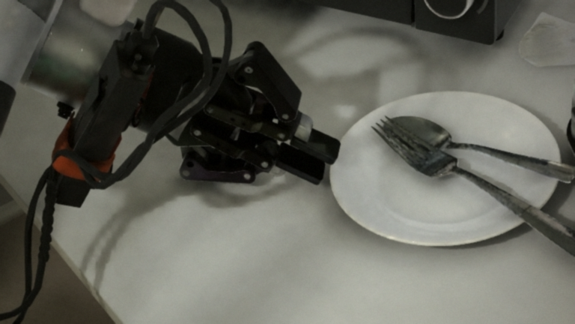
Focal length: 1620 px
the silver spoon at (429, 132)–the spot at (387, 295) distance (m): 0.17
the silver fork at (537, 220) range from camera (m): 1.14
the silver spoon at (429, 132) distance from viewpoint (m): 1.25
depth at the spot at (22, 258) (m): 2.31
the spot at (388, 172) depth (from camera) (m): 1.23
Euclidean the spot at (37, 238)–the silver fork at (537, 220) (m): 1.31
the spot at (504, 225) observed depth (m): 1.15
